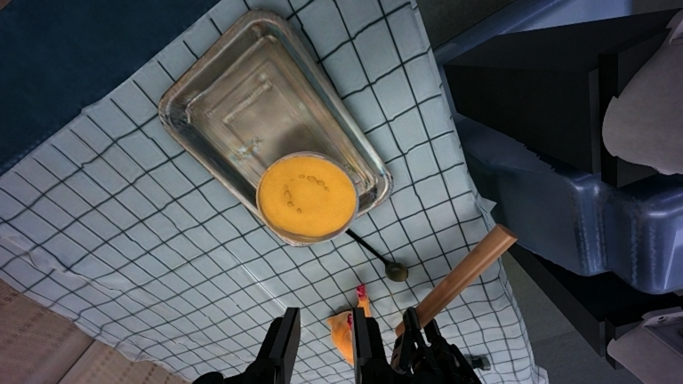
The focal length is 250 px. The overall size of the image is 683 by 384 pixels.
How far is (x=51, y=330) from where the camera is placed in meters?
0.465

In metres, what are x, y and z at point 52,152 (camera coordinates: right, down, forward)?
(-0.361, -0.049, 0.307)

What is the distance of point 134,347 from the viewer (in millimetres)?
498

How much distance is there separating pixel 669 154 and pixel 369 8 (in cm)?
32.7

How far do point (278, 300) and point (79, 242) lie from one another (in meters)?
0.314

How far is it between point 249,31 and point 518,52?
455 millimetres

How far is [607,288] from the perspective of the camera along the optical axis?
0.519 m

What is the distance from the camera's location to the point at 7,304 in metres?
0.462

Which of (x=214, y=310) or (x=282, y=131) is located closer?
(x=282, y=131)

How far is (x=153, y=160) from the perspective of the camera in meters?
0.313

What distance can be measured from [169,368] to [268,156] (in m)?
0.565

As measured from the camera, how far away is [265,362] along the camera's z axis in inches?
4.06

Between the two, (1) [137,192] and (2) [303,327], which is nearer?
(1) [137,192]

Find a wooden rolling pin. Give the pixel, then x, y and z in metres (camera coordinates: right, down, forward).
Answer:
[486,252], at (0.180, 0.076, 0.306)

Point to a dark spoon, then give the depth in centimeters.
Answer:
(396, 273), 40.5 centimeters

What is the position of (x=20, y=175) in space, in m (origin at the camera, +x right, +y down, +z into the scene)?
(-0.416, -0.021, 0.320)

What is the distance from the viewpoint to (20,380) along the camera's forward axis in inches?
15.88

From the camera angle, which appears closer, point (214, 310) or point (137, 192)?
point (137, 192)

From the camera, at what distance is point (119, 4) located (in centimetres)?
23.8
